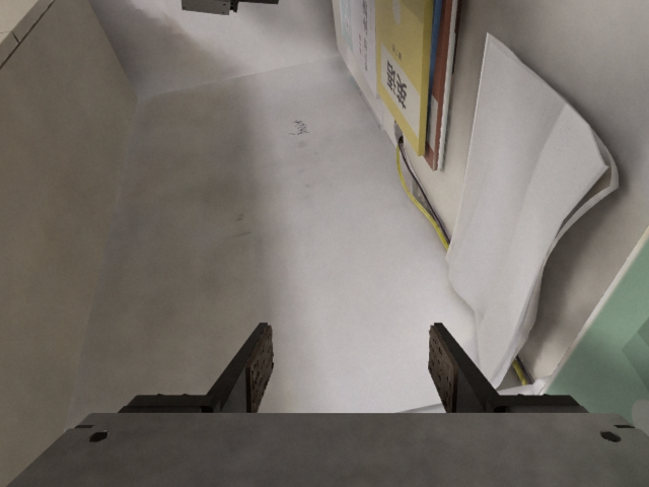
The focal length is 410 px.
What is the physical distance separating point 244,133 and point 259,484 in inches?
35.68

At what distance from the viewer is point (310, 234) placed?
2.233ft

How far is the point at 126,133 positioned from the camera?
3.186ft

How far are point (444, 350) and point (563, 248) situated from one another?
0.236 m

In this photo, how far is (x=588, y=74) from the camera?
26.8 centimetres

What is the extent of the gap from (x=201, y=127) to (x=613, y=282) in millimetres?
930

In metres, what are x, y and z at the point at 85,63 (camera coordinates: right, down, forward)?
(-0.479, -0.363, 0.849)

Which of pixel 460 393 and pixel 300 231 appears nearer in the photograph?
pixel 460 393

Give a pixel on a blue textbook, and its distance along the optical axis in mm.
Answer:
(434, 39), 436 mm

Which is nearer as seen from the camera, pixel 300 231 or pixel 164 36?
pixel 300 231

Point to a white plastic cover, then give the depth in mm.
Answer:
[531,193], 322 mm

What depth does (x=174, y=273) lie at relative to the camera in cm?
66.6

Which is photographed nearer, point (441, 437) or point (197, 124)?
point (441, 437)

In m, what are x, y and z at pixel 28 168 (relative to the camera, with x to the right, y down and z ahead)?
(-0.402, -0.102, 0.579)

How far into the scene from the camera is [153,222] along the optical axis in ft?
2.490

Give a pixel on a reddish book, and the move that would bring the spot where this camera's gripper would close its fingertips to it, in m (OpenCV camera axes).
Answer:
(429, 150), offset (0.133, -0.181, 0.351)

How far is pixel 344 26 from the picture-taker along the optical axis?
3.120 feet

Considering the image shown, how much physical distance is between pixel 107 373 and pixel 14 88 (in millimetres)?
417

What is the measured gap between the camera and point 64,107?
71.9 centimetres

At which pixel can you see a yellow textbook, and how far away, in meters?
(401, 86), 0.554 meters

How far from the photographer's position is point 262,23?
104.9 cm
